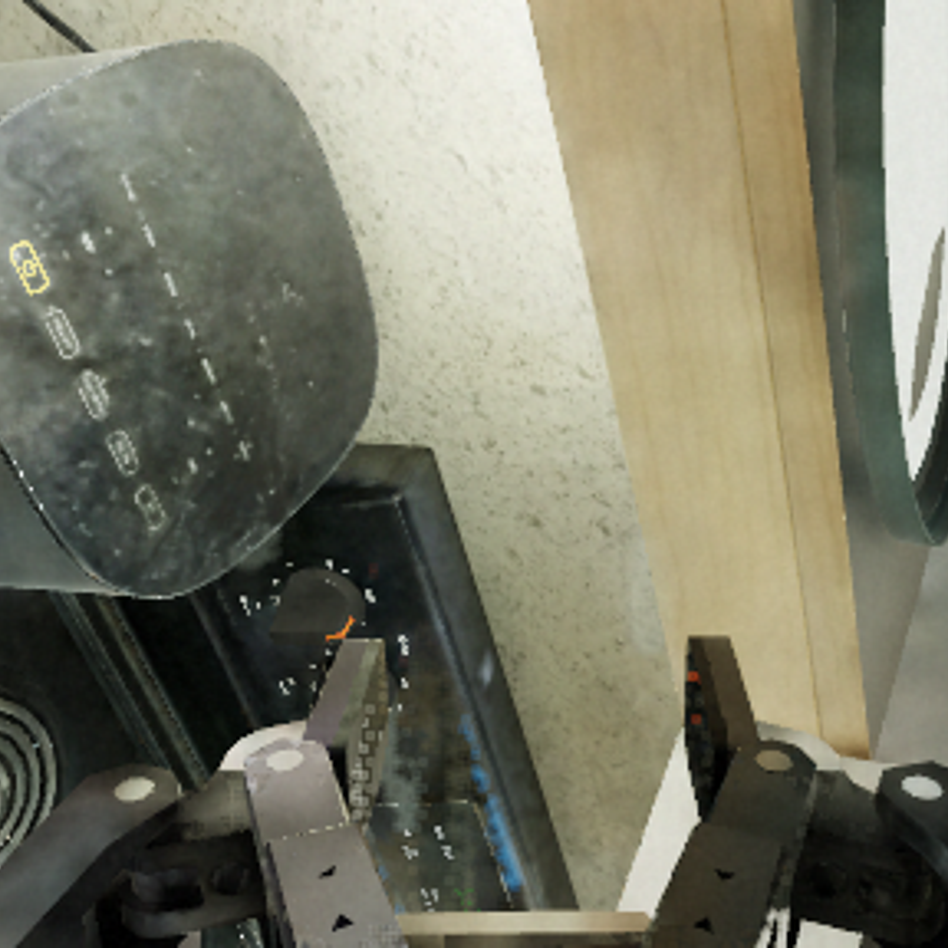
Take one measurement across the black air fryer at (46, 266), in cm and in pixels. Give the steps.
Physical span ≈ 25.5 cm
Edges: (46, 59), (46, 589)
Span in the image = 589 - 59 = 530 px
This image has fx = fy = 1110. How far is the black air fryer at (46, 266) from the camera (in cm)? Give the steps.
Depth = focal length · physical span / span in the image = 1110 · 25.5 / 530 = 53.4 cm
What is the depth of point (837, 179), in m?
0.27
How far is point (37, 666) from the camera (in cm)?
78.3
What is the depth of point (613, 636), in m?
0.81
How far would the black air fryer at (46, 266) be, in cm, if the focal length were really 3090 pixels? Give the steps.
Depth = focal length · physical span / span in the image = 3090 · 25.5 / 530 = 148.7 cm
